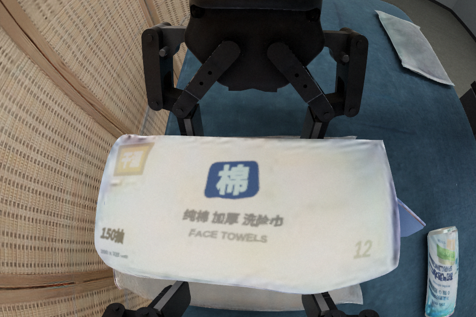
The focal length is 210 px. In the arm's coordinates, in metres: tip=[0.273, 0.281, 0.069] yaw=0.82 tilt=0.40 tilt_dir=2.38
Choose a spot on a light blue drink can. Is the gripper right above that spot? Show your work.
Light blue drink can: at (439, 268)
Where the gripper would land: (247, 271)
Error right in the image ≈ 0.279 m
Error up in the image ≈ -0.046 m
Image right, in the arm's axes = (cos(yaw), sin(yaw)) = (cos(0.82), sin(0.82)) = (0.682, 0.731)
Image up, in the arm's axes = (-sin(yaw), cos(yaw)) = (-0.731, 0.682)
Move = error right × image right + error up × image up = 0.279 × (0.682, 0.731) + (-0.046) × (-0.731, 0.682) = (0.224, 0.173) m
New position = tip + move = (0.273, 0.281) + (0.224, 0.173) = (0.497, 0.454) m
Length of the move = √(0.224² + 0.173²) = 0.283 m
Lined up (within 0.02 m)? 0.283 ≥ 0.02, so no
